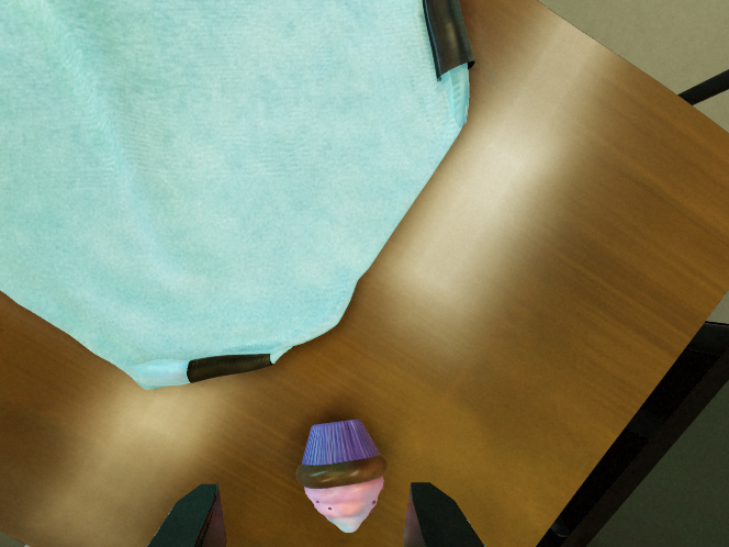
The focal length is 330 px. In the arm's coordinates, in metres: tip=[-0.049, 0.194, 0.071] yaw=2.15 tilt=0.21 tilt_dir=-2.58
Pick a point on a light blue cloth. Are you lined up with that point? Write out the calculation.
Light blue cloth: at (195, 133)
Going straight down, the gripper lands at: (317, 390)
Gap right in the image: about -0.069 m
Gap up in the image: about 0.149 m
Image right, in the arm's axes = (cos(yaw), sin(yaw)) = (cos(2.15), sin(2.15)) = (-0.547, 0.837)
Image up, in the arm's axes = (-sin(yaw), cos(yaw)) = (-0.837, -0.547)
Move = gap right * image right + gap up * image up = -0.069 * (-0.547, 0.837) + 0.149 * (-0.837, -0.547) = (-0.087, -0.139) m
New position = tip + move = (-0.049, 0.194) + (-0.087, -0.139) = (-0.136, 0.055) m
Distance to move = sqrt((-0.087)^2 + (-0.139)^2) = 0.164 m
Lined up (within 0.02 m)? 0.164 >= 0.02, so no
